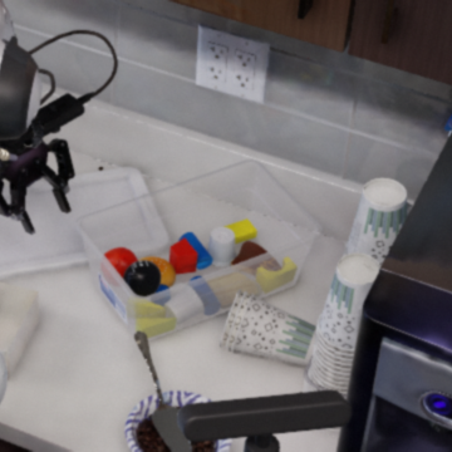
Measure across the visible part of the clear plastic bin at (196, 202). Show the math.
Actual span ≈ 34.6 cm
Edges: (94, 285), (308, 212)
Span in pixels = √((308 - 94)² + (285 - 212)²) = 226 px
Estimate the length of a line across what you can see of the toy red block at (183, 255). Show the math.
Actual span ≈ 5.4 cm
Edges: (183, 238), (183, 273)
Span in pixels = 273 - 238 = 35 px
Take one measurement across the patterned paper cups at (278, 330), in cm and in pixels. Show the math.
Actual span ≈ 7.2 cm
Edges: (269, 357), (285, 311)
Span in pixels = √((285 - 269)² + (357 - 311)²) = 49 px
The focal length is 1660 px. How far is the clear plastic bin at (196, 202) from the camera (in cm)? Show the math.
Distance = focal length · actual span / span in pixels = 1660 · 34.6 / 226 = 254.1 cm
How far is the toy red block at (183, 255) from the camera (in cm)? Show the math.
Distance = focal length · actual span / span in pixels = 1660 · 5.4 / 35 = 256.1 cm
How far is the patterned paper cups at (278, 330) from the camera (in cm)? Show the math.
Distance = focal length · actual span / span in pixels = 1660 · 7.2 / 49 = 243.9 cm
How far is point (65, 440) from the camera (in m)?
2.34
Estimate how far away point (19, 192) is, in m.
2.38
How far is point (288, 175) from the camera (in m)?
2.63
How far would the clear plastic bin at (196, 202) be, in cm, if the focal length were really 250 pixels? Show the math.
Distance = focal length · actual span / span in pixels = 250 · 34.6 / 226 = 38.3 cm
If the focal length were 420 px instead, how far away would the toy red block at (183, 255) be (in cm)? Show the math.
Distance = focal length · actual span / span in pixels = 420 · 5.4 / 35 = 64.8 cm
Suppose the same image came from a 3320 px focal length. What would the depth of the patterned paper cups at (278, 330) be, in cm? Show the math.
Distance = focal length · actual span / span in pixels = 3320 · 7.2 / 49 = 487.8 cm
